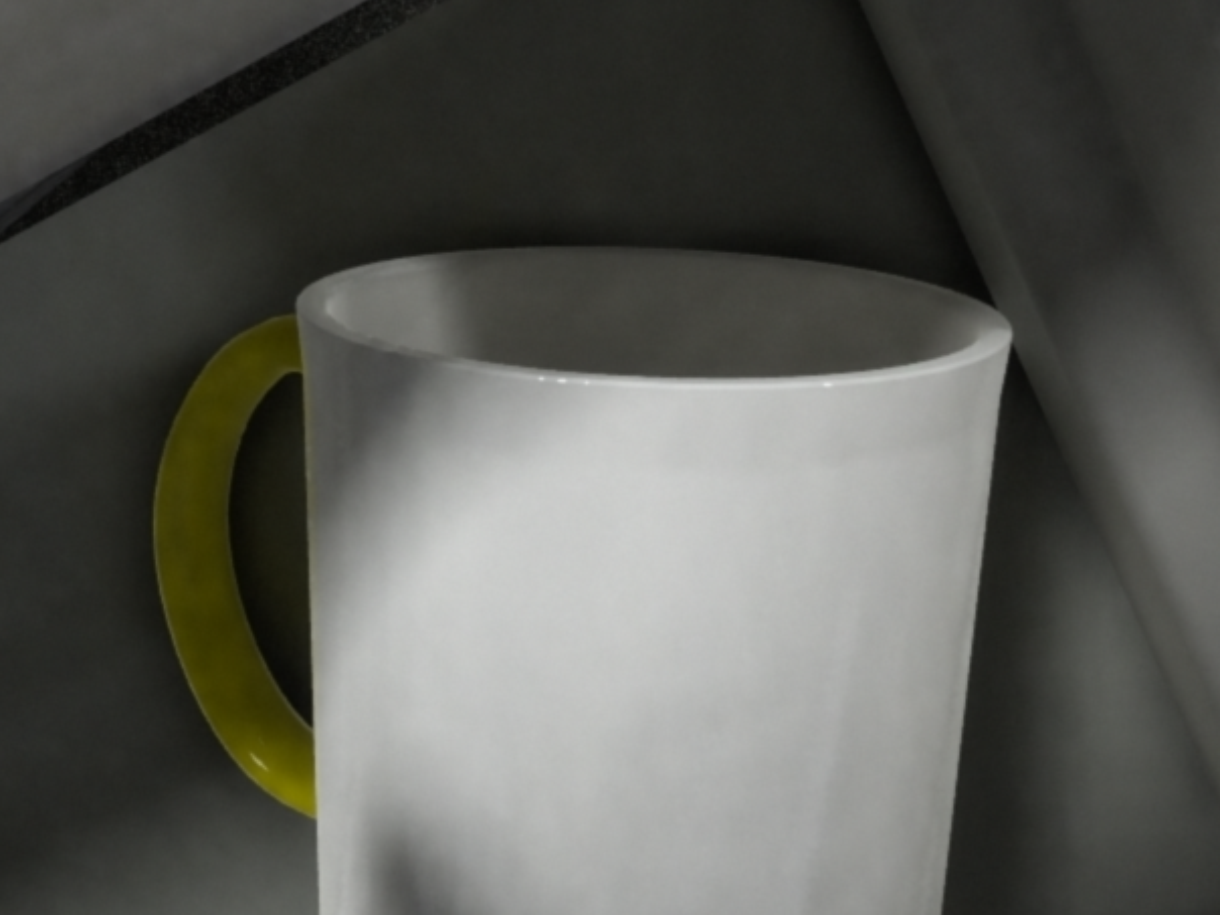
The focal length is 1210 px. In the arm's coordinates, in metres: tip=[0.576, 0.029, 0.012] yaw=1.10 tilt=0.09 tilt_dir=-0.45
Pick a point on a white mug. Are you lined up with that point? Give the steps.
White mug: at (568, 754)
Spot straight below the gripper: (567, 632)
Error right in the picture ≈ 0.000 m
Error up in the picture ≈ -0.013 m
Picture right, in the arm's axes = (cos(yaw), sin(yaw)) = (cos(1.10), sin(1.10)) = (0.454, 0.891)
Picture up, in the arm's axes = (-sin(yaw), cos(yaw)) = (-0.891, 0.454)
Move = error right × picture right + error up × picture up = 0.000 × (0.454, 0.891) + (-0.013) × (-0.891, 0.454) = (0.012, -0.006) m
Goal = tip + move = (0.576, 0.029) + (0.012, -0.006) = (0.588, 0.023) m
Distance to move = √(0.012² + (-0.006)²) = 0.013 m
Lined up (within 0.02 m)? 0.013 < 0.02, so yes
